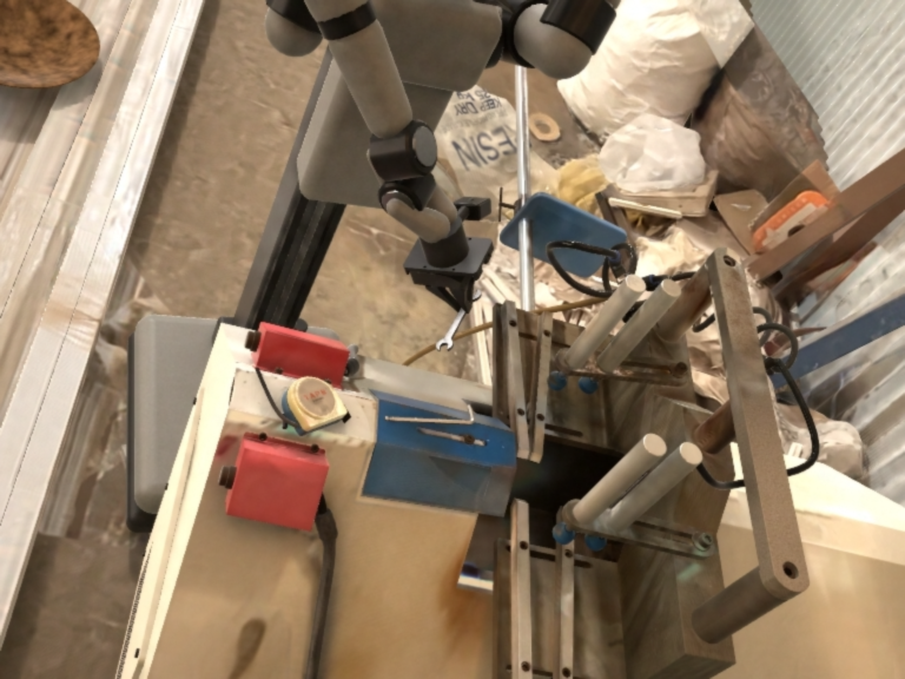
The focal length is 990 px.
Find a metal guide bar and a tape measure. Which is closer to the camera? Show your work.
Metal guide bar: pixel (513, 399), depth: about 134.1 cm
Tape measure: pixel (323, 404), depth: about 112.3 cm
Comparison: 112.3 < 134.1
Closer: tape measure
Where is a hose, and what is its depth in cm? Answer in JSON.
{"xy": [817, 445], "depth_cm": 115.0}
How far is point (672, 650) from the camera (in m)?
1.098
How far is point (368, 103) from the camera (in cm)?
109.2
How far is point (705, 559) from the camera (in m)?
1.153
